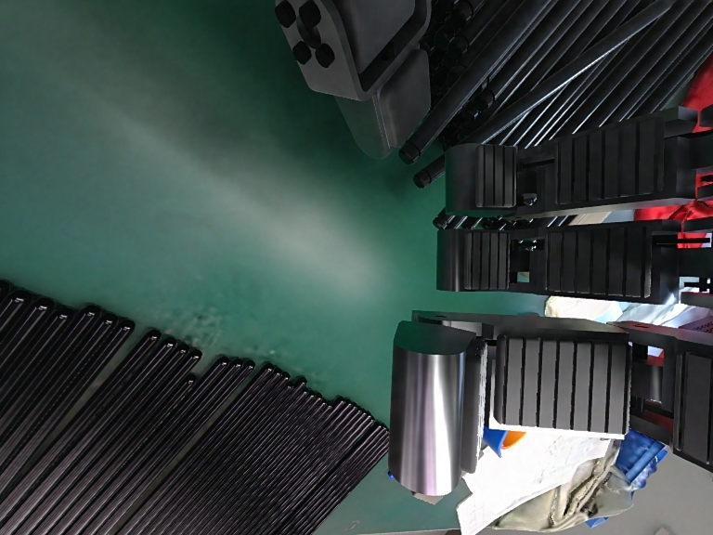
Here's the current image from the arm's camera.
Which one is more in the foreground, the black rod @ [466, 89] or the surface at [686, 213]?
The black rod @ [466, 89].
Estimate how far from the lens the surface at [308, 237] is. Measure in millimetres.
173 millimeters.
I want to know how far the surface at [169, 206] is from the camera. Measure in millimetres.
136 millimeters.
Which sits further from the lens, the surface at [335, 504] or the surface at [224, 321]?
The surface at [335, 504].
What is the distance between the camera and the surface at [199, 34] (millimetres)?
117 millimeters.
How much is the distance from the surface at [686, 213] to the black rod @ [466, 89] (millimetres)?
400 millimeters.
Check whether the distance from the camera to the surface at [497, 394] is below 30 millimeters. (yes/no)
No.
